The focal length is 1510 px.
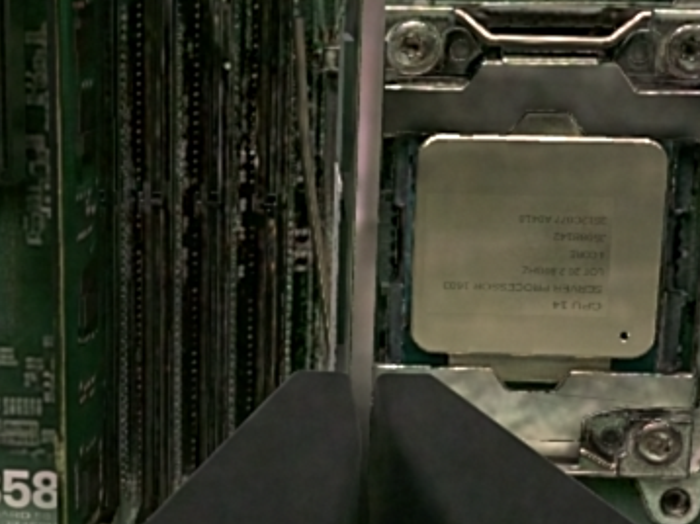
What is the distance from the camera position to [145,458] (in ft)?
0.907

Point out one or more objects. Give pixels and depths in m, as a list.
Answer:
- cpu [528, 247]: 0.265 m
- memory module [77, 255]: 0.252 m

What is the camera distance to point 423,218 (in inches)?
10.42

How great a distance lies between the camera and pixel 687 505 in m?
0.281

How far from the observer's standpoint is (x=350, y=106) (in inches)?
4.43

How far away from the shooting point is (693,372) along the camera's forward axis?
10.67 inches

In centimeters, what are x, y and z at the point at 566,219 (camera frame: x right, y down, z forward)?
(3.7, -0.7, 26.4)

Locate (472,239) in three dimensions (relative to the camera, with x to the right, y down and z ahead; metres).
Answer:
(0.021, -0.004, 0.265)

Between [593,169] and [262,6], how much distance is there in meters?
0.063

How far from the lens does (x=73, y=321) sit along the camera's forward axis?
0.824ft

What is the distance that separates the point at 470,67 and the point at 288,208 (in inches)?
1.58

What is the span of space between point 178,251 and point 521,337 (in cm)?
6.4

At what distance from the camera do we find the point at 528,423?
0.272 metres

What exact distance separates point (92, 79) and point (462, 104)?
6.4 cm

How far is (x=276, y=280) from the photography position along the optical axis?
270 mm
